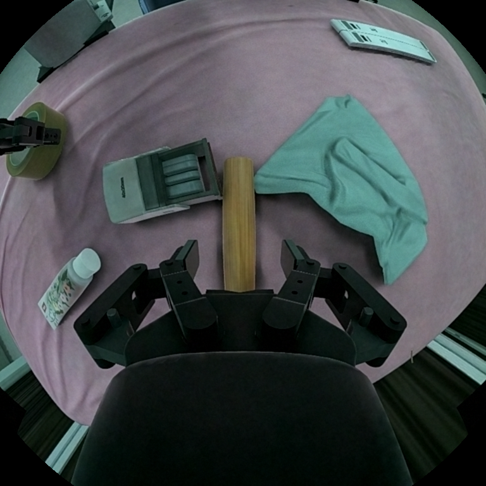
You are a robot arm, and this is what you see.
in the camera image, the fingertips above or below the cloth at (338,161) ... below
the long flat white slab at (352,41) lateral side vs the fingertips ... right
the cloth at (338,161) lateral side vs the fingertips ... right
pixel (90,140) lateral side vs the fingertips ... left
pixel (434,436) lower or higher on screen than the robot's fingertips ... lower
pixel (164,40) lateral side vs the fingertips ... left
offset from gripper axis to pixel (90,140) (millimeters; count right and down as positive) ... (-187, -116)
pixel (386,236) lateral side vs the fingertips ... right
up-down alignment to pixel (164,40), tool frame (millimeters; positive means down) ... -263
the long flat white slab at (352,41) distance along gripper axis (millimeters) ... 110
